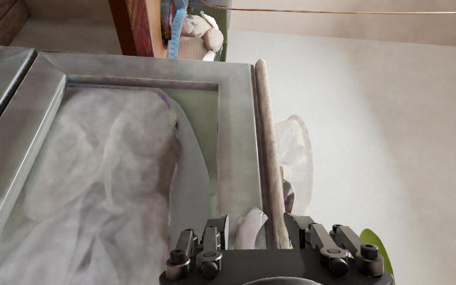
> Looking at the image, is pixel (31,66) situated on the gripper's left or right?
left
> Sideways and up-down adjustment to point the claw at pixel (18,106) (m)?
left: 0.298 / up: 0.105
> Find the depth of pixel (251,177). Answer in m. Leave out the unit.
0.324
> Is the pointing axis of your fingers within 0.04 m of pixel (251,177)? (Y/N)
Y.
